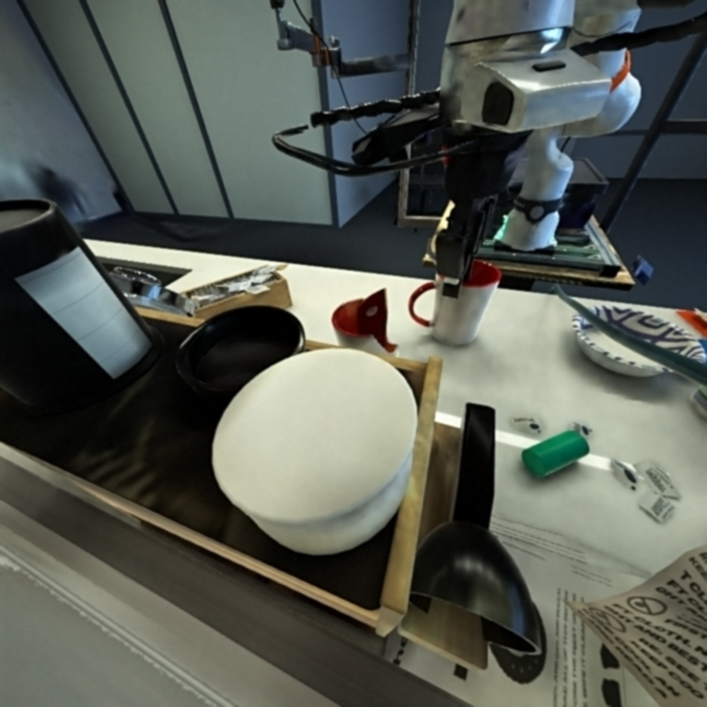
* **distance camera to the green block near (561, 452):** 0.29 meters
* **estimated 3D distance, the green block near (561, 452) to the white container near (300, 475):** 0.32 meters
* **range to the white container near (300, 475):** 0.07 meters
* **the black scoop near (456, 552) distance from lens:** 0.11 meters
* **point (561, 58) camera distance:** 0.19 meters
* **3D distance between point (561, 58) and the black utensil near (478, 442):** 0.27 meters
* **farther object (the black utensil near (478, 442) | point (478, 13)):** Point (478, 13)
